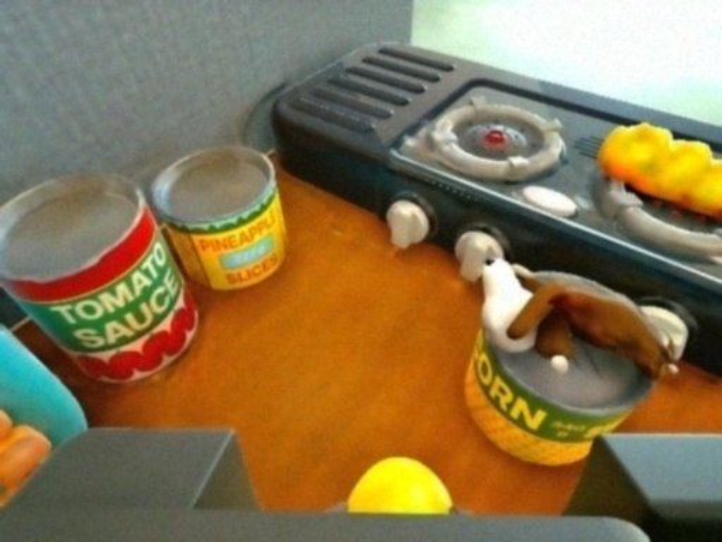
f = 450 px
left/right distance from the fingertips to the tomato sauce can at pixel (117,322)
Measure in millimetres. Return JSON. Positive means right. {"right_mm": -123}
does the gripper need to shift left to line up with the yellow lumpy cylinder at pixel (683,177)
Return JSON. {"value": false}
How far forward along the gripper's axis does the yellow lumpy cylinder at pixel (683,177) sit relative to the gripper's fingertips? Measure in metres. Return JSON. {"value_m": 0.135}
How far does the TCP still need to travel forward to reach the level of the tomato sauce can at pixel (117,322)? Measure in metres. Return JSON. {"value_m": 0.064}
